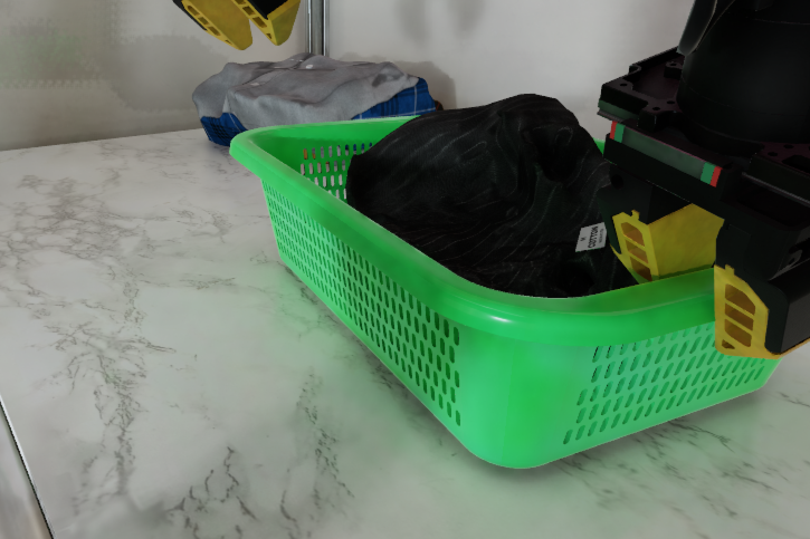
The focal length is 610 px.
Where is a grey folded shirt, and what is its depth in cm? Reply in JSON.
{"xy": [352, 89], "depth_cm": 76.5}
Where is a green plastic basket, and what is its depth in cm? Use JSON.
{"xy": [537, 379], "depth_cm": 24.8}
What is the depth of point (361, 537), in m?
0.254
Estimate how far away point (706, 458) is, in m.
0.299
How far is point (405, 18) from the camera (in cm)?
97.3
